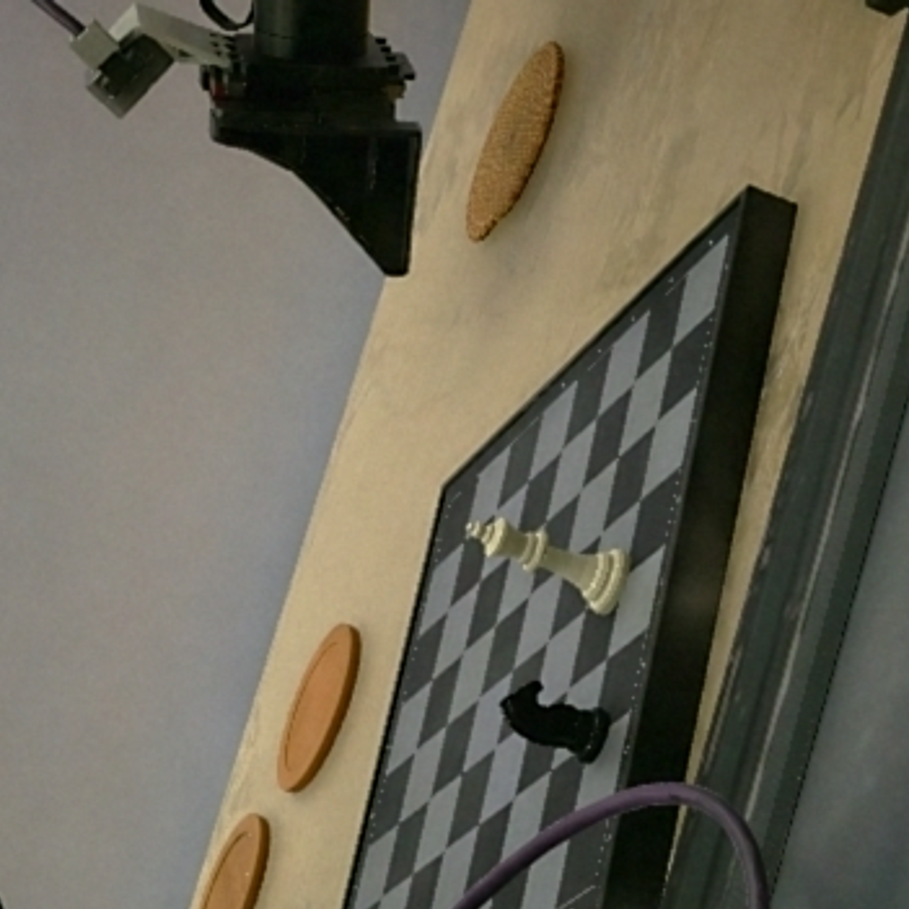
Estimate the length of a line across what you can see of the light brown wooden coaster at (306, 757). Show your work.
Real span: about 9.0 cm
Edge pixels: (285, 792), (352, 627)
Span in pixels = sqrt((352 - 285)^2 + (792 - 627)^2) = 178 px
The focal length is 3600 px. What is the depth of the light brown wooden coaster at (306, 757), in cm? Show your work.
Depth = focal length * real span / span in pixels = 3600 * 9.0 / 178 = 182.0 cm
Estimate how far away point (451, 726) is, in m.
1.544
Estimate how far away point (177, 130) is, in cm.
207.7
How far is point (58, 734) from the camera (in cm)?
200.1
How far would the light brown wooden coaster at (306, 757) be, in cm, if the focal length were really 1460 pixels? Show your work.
Depth = focal length * real span / span in pixels = 1460 * 9.0 / 178 = 73.8 cm
